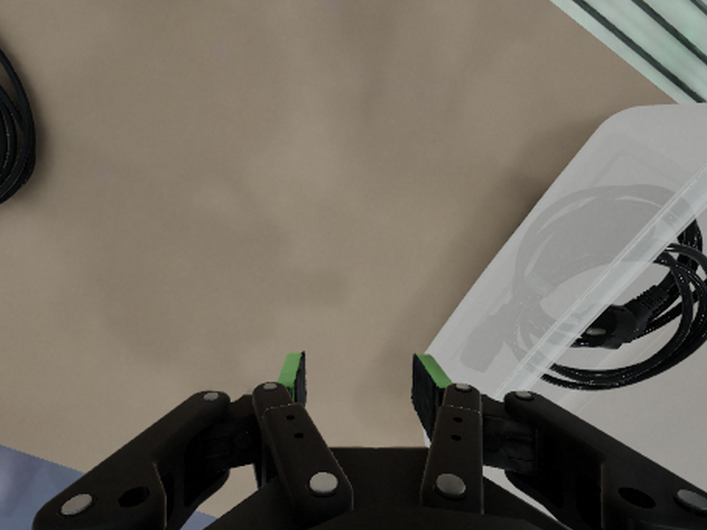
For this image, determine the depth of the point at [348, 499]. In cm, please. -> 7.5 cm.
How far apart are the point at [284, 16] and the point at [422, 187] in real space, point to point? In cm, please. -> 15.4 cm.
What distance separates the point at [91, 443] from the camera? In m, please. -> 0.399 m.
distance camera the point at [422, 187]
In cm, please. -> 27.7 cm.
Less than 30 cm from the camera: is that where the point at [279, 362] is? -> No.
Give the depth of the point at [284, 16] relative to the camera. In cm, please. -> 21.5 cm.
